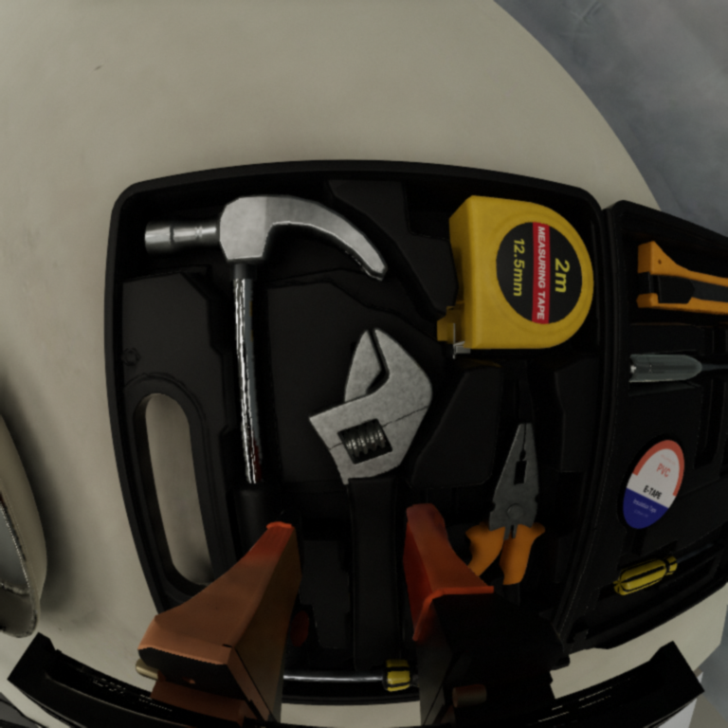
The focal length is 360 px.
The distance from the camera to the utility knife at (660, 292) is 12.5 centimetres.
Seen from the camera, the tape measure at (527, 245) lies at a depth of 11.3 centimetres.
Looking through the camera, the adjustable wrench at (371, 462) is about 13.0 centimetres away.
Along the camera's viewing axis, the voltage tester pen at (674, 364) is 13.1 centimetres out.
